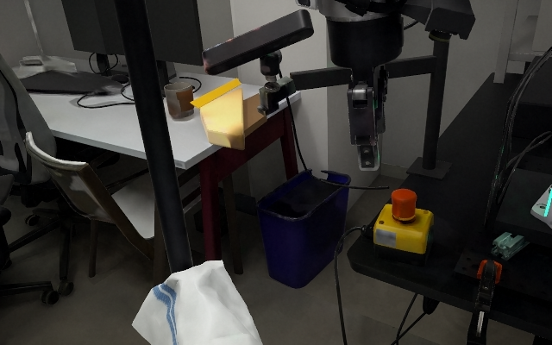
To fit around the emergency stop button at (407, 206), the fingers should spread 3.3 cm.
